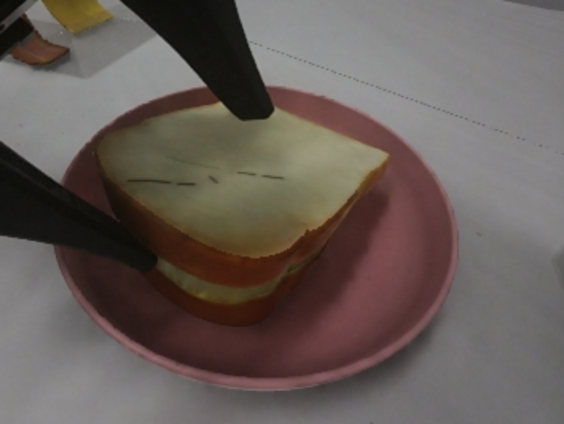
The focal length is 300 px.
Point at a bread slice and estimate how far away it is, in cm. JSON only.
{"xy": [177, 200], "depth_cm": 10.3}
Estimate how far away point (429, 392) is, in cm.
12.8
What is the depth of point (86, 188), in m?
0.173
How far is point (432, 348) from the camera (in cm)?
14.1
